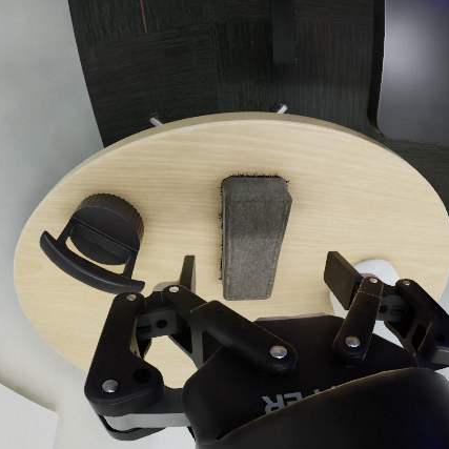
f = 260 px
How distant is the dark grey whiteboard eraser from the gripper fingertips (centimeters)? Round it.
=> Distance from the fingertips to the dark grey whiteboard eraser: 4 cm.
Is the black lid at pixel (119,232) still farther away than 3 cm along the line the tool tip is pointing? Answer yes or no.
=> Yes
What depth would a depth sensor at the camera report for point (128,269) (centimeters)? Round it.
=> From the viewpoint of this photo, point (128,269) is 20 cm away.
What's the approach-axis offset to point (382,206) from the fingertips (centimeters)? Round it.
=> Only counting the approach direction, point (382,206) is forward of the fingertip plane by 6 cm.
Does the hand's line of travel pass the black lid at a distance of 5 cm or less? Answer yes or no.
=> No
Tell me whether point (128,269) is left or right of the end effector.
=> In the photo, point (128,269) is found to the left of the gripper.
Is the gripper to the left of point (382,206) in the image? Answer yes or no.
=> Yes
